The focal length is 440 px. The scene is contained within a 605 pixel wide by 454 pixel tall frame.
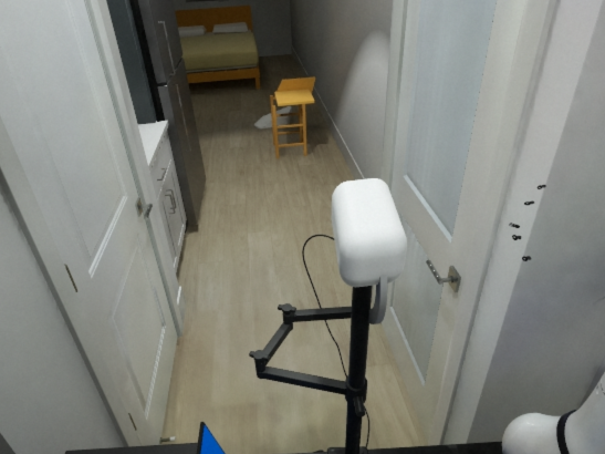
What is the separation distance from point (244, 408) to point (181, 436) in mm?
314

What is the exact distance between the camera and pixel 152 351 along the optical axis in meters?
1.99

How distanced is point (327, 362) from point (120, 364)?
1134 mm

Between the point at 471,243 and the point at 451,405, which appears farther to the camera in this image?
the point at 451,405

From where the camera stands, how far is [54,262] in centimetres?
112.0

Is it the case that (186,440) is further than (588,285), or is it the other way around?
(186,440)

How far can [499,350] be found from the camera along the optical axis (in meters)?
1.28

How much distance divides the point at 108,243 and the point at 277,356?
3.898 feet

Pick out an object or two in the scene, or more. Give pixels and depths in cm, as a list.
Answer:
- white rounded box (377, 255): 62.0 cm

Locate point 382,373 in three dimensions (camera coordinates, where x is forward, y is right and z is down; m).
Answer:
(2.275, 0.409, 0.756)

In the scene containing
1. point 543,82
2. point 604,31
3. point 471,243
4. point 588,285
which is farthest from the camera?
point 471,243

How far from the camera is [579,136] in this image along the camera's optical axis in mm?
917

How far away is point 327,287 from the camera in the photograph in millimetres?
2834

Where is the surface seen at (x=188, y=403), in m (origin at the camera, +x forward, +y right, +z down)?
(2.158, -0.566, 0.876)

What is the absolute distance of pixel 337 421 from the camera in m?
2.06

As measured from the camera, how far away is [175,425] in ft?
6.76

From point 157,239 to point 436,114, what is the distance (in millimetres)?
1426

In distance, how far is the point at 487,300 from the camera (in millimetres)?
1286
